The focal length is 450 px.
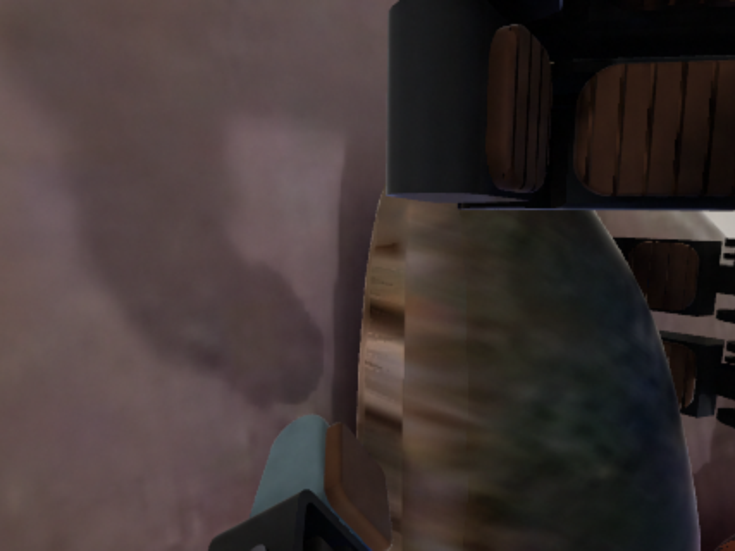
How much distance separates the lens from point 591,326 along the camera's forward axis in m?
0.099

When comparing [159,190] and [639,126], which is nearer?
[639,126]

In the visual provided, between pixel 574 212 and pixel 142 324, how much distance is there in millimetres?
108

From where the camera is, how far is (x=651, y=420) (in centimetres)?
9.9

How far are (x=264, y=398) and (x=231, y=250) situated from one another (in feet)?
0.130

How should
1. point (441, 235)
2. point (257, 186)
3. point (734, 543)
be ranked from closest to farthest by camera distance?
point (441, 235) → point (257, 186) → point (734, 543)

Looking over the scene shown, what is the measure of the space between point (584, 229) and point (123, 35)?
0.126 m

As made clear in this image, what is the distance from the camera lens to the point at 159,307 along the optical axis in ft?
0.371

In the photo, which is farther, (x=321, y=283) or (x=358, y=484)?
(x=321, y=283)

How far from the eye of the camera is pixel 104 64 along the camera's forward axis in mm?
116

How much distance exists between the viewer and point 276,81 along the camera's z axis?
129 millimetres

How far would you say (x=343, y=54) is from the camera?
0.136 meters

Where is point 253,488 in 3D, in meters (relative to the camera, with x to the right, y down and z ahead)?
(-0.028, 0.053, 0.115)

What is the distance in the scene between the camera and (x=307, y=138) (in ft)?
0.426

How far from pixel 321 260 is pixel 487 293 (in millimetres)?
49

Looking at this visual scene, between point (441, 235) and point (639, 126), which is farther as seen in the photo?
point (441, 235)

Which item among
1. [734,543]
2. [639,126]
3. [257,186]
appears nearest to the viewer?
[639,126]

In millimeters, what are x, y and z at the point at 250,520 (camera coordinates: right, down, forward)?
(-18, 37, 69)

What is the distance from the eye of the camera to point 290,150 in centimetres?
12.8

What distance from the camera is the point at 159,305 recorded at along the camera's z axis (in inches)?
4.46

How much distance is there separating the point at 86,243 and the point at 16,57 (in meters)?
0.047

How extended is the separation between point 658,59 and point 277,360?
0.333 ft

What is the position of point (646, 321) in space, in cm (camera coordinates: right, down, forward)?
(6.7, 1.1, 10.5)
